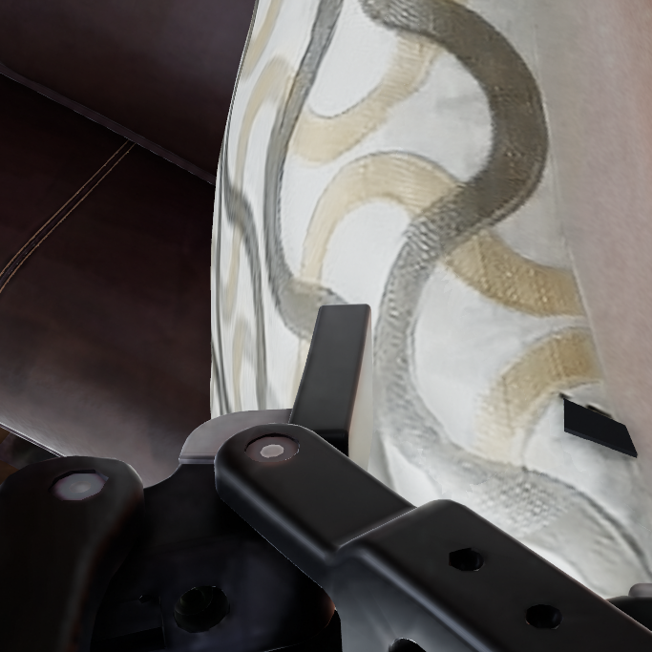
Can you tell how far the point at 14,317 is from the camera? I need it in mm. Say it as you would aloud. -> seven hundred twenty-three millimetres
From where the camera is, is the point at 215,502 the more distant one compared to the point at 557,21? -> no
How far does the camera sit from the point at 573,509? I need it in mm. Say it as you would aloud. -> three hundred ten millimetres
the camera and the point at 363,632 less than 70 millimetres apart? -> no
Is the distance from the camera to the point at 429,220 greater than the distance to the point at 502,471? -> yes
